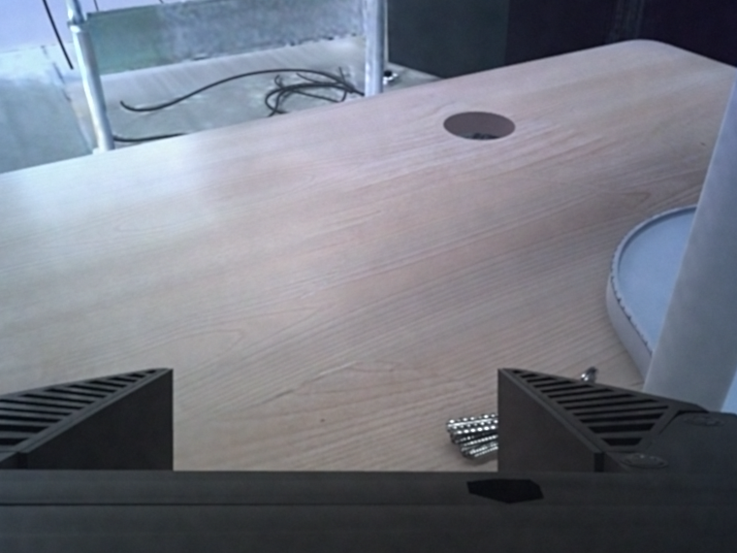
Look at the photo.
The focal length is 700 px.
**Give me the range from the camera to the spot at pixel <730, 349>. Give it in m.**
0.174 m.

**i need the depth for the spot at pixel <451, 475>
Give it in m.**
0.028 m.

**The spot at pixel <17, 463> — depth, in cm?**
8.7 cm.

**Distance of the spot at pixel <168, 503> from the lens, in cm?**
2.4 cm.

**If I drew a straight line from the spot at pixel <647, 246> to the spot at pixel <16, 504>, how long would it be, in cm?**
35.1 cm.

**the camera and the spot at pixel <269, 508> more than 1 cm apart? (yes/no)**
Yes.

